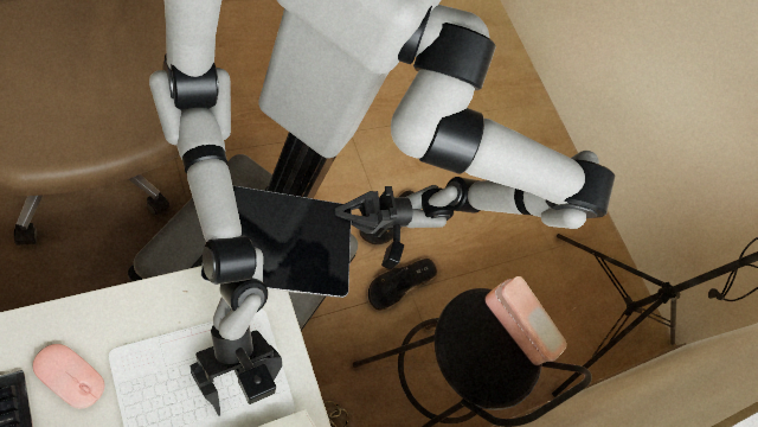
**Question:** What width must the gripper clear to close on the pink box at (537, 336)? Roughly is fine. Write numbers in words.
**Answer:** Eleven centimetres.

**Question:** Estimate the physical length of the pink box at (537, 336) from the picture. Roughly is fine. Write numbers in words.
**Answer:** Twenty-three centimetres.

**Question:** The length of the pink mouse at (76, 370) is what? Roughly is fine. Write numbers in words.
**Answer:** Eleven centimetres.

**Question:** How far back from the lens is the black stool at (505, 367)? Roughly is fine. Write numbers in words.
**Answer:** One hundred forty-seven centimetres.

